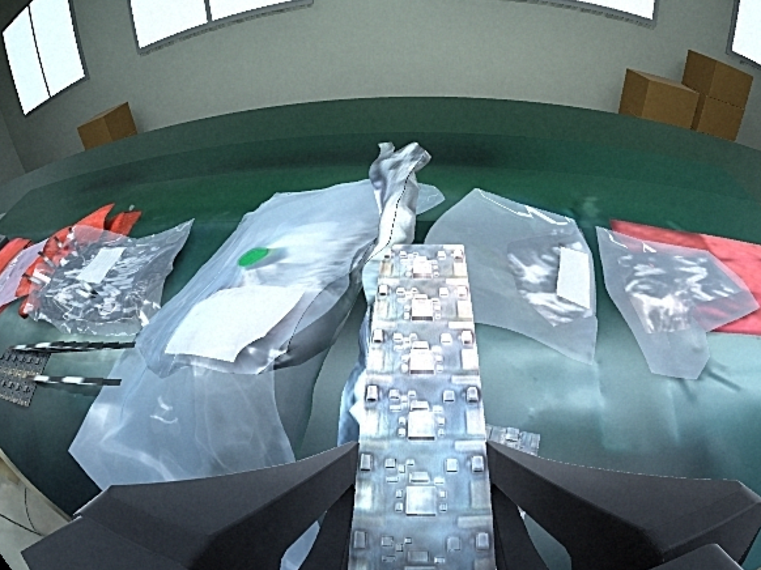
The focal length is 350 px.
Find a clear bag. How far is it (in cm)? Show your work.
Pixel: (543, 272)
Endpoints: (427, 234), (596, 297)
Span in pixels = sqrt((596 - 427)^2 + (297 - 234)^2) = 180 px
Actual span ≈ 15.5 cm
Depth = focal length * actual span / span in pixels = 350 * 15.5 / 180 = 30.1 cm
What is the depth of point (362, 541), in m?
0.07
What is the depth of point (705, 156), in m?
0.53
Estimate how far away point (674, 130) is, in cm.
63.6
